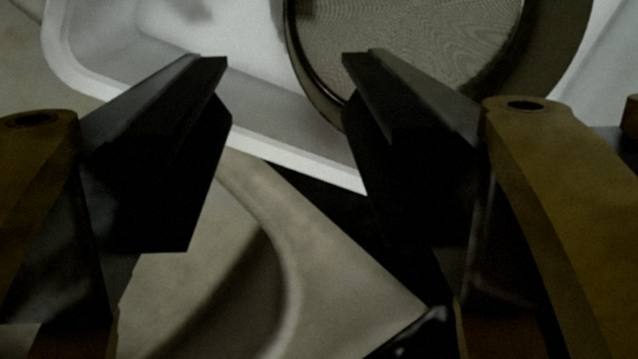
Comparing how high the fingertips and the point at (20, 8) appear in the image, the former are lower.
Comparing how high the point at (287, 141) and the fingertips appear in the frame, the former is lower.
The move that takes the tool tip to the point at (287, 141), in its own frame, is 0.0in right, 1.2in down and 1.6in forward.
